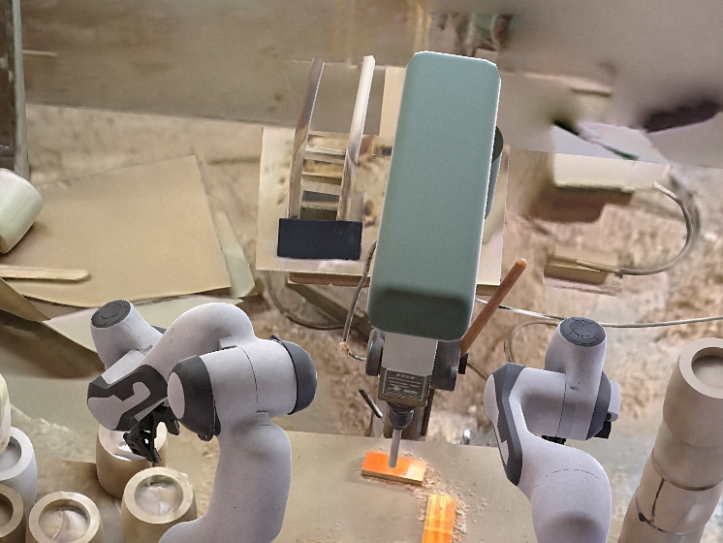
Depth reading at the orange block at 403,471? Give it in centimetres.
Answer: ~359 cm.
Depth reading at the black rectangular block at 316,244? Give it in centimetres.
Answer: ~383 cm.
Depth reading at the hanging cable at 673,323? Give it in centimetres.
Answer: ~383 cm.
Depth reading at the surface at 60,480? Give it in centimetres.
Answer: ~376 cm.
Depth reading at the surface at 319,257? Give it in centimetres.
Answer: ~384 cm.
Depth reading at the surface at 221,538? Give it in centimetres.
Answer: ~292 cm.
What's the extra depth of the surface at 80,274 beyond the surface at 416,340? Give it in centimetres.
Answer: ~107 cm.
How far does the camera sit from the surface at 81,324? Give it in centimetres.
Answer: ~410 cm.
